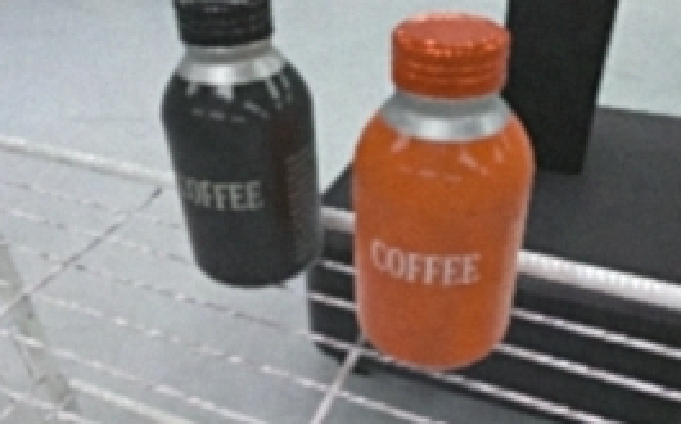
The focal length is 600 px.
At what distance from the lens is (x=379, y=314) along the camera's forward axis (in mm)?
229

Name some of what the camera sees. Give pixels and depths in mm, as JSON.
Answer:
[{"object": "black capped bottle", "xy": [229, 106], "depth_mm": 232}, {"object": "orange capped bottle", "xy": [417, 191], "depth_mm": 190}]

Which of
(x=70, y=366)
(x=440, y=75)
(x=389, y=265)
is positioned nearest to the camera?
(x=440, y=75)

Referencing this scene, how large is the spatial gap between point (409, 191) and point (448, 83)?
0.116 ft

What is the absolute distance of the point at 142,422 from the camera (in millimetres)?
939

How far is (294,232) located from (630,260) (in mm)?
607

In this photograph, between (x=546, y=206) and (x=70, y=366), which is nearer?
(x=546, y=206)

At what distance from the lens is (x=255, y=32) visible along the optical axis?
23.0cm

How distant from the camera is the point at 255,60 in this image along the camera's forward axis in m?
0.237

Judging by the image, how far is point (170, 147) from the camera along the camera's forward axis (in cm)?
25.1

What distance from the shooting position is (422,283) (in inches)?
8.19

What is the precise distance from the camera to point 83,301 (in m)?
1.189

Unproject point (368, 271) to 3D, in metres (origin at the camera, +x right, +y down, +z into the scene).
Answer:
(0.011, 0.022, 0.223)

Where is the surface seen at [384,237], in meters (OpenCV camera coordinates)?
(0.016, 0.009, 0.206)

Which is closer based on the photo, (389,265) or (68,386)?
(389,265)

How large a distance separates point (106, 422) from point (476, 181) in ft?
3.018

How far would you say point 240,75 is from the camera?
233 mm

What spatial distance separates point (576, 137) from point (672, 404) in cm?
39.6
